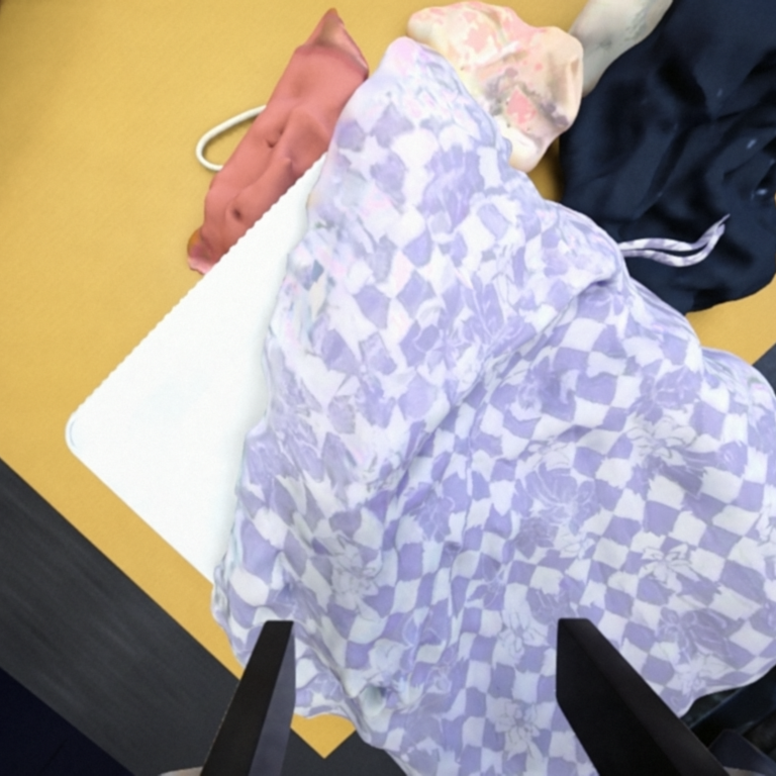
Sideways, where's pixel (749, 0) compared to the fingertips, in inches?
Approximately 9.0 in to the right.
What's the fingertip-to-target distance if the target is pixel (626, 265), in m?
0.329 m, roughly.
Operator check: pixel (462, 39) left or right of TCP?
The answer is right.
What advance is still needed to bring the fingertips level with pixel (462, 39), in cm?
I'd say 19.4 cm.
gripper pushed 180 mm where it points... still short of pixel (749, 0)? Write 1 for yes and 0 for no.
0
